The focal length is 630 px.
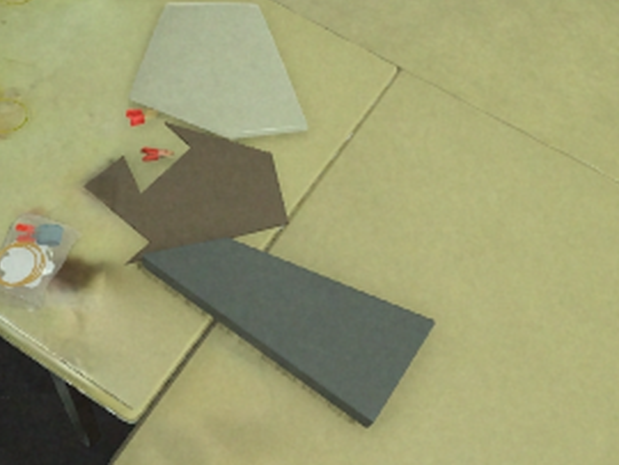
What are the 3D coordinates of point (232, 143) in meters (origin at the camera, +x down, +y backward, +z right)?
(-0.098, -0.684, -0.085)

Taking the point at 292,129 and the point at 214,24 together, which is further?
the point at 214,24

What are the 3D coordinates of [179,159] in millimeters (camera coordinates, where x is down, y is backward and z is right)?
(-78, -659, -138)

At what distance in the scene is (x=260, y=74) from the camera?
2.408ft

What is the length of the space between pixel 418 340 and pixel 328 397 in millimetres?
99

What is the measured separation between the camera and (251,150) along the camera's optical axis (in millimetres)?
684

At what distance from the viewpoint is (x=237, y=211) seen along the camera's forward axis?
2.091 feet

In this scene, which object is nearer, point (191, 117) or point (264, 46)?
point (191, 117)

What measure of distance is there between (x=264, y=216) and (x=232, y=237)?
42 millimetres

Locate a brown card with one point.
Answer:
(221, 191)

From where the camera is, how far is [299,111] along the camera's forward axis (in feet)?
2.371

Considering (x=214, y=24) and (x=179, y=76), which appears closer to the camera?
(x=179, y=76)

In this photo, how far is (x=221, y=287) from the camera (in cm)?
56.8

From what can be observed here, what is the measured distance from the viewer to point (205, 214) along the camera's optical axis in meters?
0.629

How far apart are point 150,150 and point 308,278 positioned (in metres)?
0.219

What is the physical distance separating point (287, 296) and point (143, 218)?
164 millimetres

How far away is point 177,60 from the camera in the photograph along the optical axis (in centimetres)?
71.9

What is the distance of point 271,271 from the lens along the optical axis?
1.924 feet
